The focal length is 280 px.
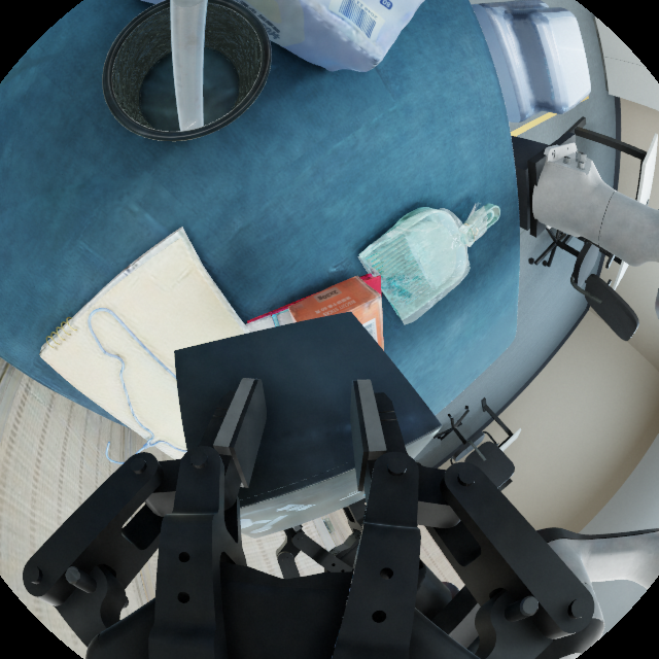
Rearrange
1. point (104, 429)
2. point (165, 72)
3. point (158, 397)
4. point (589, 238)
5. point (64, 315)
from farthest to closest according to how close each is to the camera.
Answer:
point (104, 429) > point (589, 238) > point (158, 397) > point (64, 315) > point (165, 72)

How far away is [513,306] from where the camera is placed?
599 millimetres

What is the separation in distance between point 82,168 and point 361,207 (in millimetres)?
279

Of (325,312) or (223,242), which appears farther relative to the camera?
(325,312)

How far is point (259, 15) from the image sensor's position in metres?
0.102

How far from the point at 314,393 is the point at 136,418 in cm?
31.5

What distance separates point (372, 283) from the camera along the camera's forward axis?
13.44 inches

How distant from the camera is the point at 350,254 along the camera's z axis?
1.045 feet

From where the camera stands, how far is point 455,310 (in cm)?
48.4

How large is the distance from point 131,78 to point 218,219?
5.91 inches

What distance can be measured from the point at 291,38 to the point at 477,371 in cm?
81.1

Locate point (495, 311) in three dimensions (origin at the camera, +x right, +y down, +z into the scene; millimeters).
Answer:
(377, -41, 566)

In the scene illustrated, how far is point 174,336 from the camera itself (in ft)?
0.884

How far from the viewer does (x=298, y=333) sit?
153 millimetres

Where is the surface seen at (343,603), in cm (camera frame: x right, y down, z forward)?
(0.3, 5.2, 3.6)

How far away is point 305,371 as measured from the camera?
0.443ft

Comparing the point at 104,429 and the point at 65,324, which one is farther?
the point at 104,429

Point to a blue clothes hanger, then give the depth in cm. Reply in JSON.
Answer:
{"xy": [120, 374], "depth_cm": 25.6}
